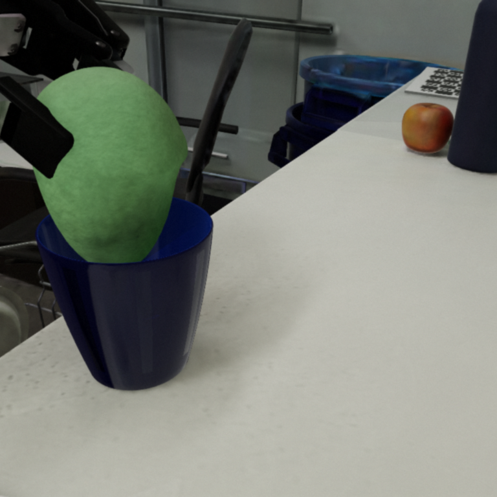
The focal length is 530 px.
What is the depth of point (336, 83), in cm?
144.2
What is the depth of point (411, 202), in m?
0.52
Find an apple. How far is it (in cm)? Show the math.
Location: (434, 126)
Endpoints: (428, 103), (428, 153)
Apparent span = 153 - 103 = 50 px
Physical span ≈ 6.5 cm
Distance = focal length × physical span / apparent span = 530 × 6.5 / 50 = 68.9 cm
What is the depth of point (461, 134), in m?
0.61
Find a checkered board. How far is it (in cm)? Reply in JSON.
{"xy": [435, 77], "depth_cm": 116.6}
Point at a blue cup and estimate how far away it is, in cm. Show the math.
Location: (146, 312)
Endpoints: (59, 307), (204, 286)
Apparent span = √((204 - 59)² + (307 - 286)²) = 147 px
Physical span ≈ 6.4 cm
Distance = focal length × physical span / apparent span = 530 × 6.4 / 147 = 23.1 cm
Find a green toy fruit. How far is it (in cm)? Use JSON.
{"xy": [143, 149], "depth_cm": 21.0}
